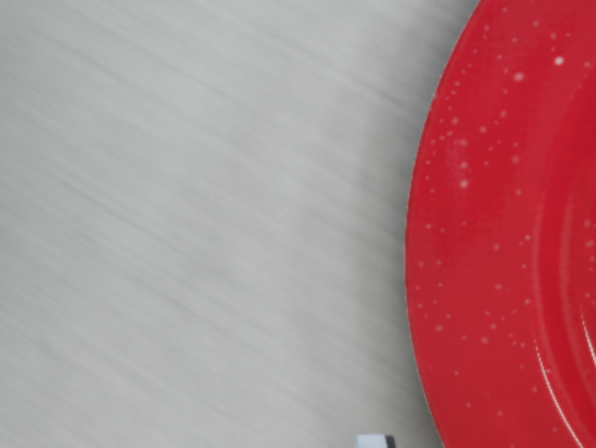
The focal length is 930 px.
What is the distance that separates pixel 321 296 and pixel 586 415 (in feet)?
0.279

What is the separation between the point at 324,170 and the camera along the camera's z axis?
280mm

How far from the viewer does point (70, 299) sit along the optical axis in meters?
0.318

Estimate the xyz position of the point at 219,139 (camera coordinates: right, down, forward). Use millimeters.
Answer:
(-24, -26, 288)

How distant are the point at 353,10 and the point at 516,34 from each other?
0.172 feet

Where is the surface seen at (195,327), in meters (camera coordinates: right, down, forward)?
(-0.033, 0.034, 0.305)

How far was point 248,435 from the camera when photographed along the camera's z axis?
0.308 m

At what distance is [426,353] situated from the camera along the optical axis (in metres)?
0.257

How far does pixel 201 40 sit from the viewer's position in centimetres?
28.3

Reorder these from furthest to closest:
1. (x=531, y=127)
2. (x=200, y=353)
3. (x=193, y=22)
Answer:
(x=200, y=353) > (x=193, y=22) > (x=531, y=127)

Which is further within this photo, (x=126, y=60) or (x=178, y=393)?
(x=178, y=393)

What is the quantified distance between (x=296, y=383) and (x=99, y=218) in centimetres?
8.4

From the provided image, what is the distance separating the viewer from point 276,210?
11.32 inches

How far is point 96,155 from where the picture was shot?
0.303 meters

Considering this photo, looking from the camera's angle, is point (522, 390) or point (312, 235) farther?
point (312, 235)

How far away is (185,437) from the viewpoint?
0.316 m

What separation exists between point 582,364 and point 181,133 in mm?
138

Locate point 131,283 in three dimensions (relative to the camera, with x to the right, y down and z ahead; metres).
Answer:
(-0.055, 0.020, 0.309)

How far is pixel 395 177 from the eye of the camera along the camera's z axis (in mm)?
273

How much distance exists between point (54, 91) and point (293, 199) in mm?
87

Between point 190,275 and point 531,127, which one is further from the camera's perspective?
point 190,275

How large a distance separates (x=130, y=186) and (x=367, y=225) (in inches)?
3.13

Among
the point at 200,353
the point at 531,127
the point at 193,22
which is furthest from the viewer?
the point at 200,353
